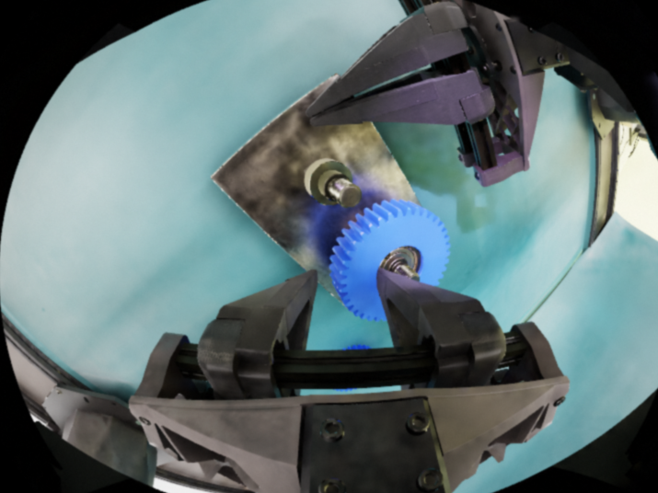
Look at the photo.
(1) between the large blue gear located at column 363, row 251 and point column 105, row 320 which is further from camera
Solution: point column 105, row 320
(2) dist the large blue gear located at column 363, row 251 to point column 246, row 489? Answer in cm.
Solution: approx. 69.4 centimetres
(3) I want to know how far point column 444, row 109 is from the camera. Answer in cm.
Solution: approx. 10.8 centimetres
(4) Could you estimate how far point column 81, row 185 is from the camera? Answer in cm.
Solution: approx. 13.3 centimetres
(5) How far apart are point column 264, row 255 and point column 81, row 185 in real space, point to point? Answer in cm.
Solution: approx. 15.9 centimetres
